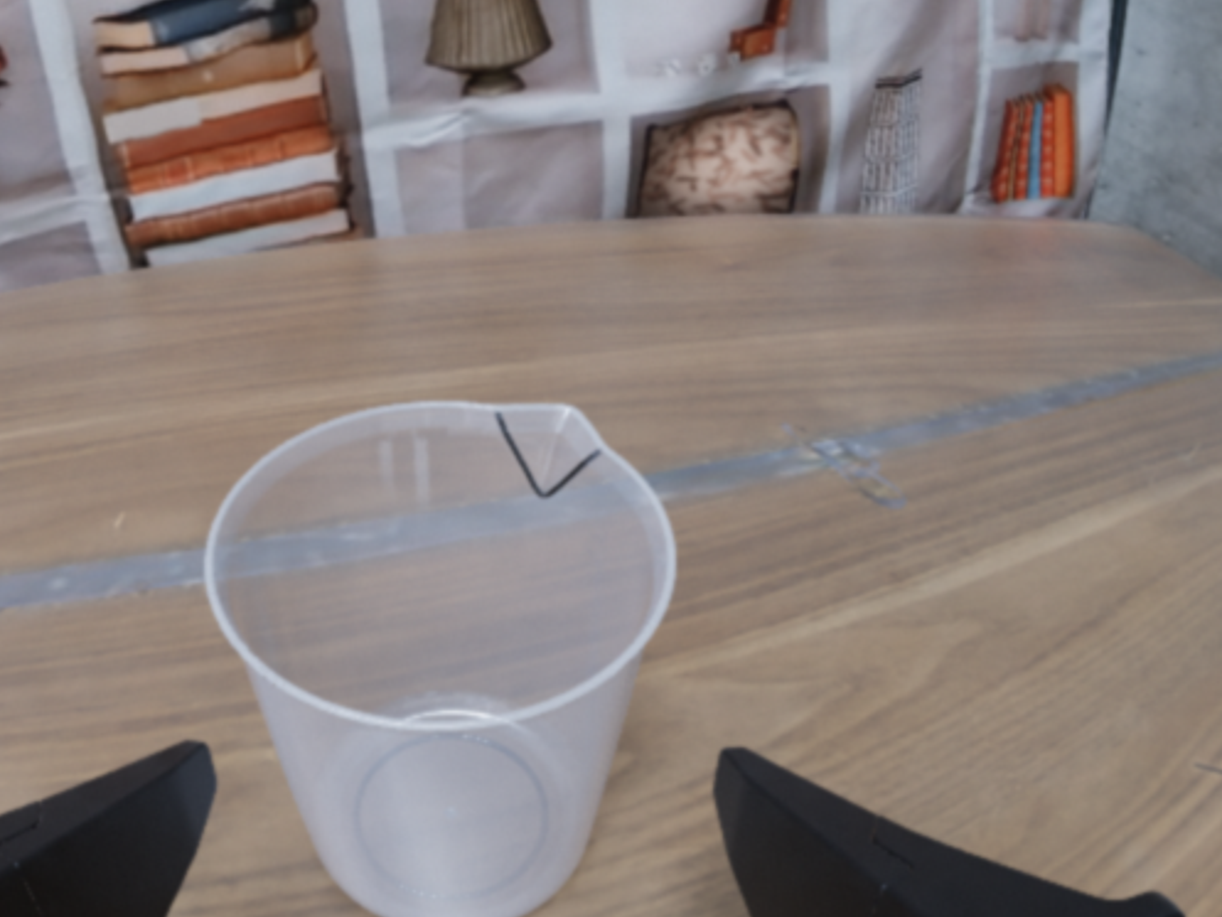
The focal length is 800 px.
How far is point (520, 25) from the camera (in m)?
0.442
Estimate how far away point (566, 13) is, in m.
0.447
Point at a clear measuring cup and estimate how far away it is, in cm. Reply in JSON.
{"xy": [492, 662], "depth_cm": 19.5}
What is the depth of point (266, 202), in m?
0.448
